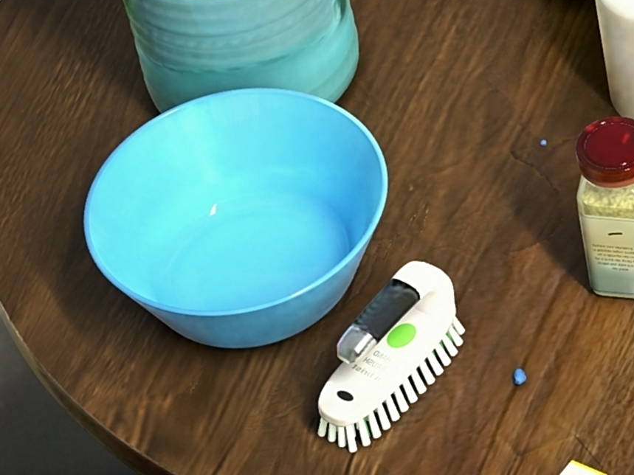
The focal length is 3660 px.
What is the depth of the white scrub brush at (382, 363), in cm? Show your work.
Physical size ~ 11.2 cm
Endpoints: (318, 435), (452, 286)
Apparent size = sqrt((452 - 318)**2 + (435 - 286)**2) = 200 px
Depth = focal length * physical size / apparent size = 3660 * 11.2 / 200 = 205.0 cm
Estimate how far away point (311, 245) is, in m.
2.135
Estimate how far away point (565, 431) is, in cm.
201.8
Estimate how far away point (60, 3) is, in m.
2.316
